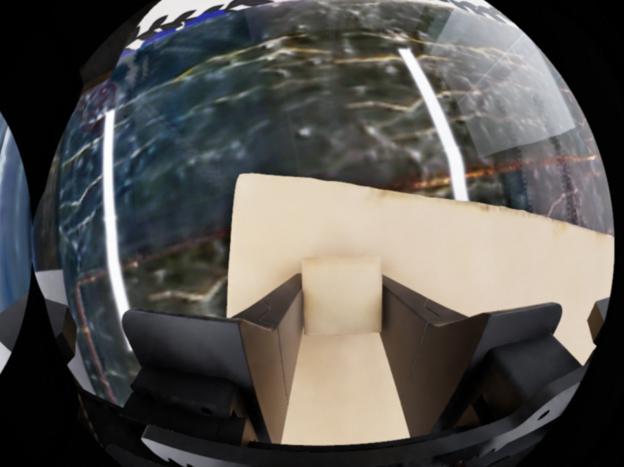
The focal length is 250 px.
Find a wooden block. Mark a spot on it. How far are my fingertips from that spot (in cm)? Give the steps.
Where the fingertips would meet: pixel (334, 284), depth ≈ 11.4 cm
Wooden block: pixel (348, 282), depth ≈ 9.1 cm
Ahead = object depth - fingertip depth = 9.1 - 11.4 = -2.3 cm
Right of the fingertips ≈ 0.4 cm
Down from the fingertips ≈ -0.4 cm
Distance = sqrt(ahead^2 + right^2 + down^2) = sqrt((-2.3)^2 + 0.4^2 + (-0.4)^2) = 2.4 cm
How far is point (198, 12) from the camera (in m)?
0.140
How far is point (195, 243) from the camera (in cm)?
13.2
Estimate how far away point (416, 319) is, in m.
0.068
